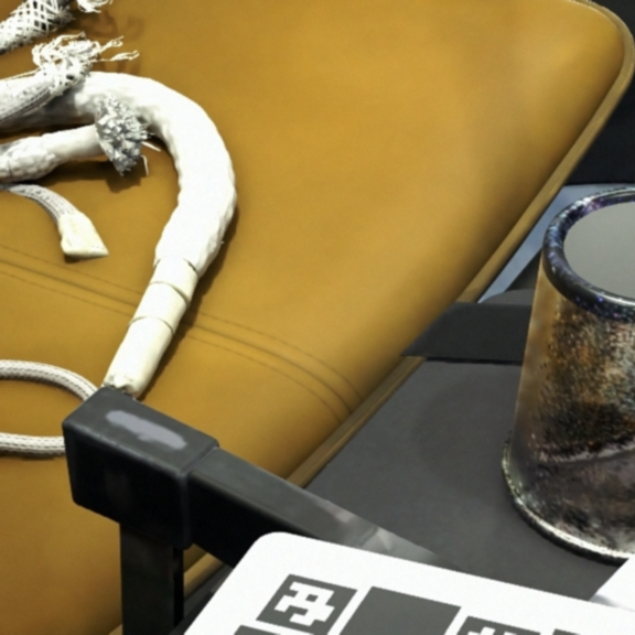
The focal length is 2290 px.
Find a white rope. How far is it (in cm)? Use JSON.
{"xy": [125, 127], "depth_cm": 78.8}
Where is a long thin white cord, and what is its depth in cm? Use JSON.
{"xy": [35, 375], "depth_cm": 69.9}
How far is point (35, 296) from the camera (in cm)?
74.5
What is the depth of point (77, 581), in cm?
61.8
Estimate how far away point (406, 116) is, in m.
0.82
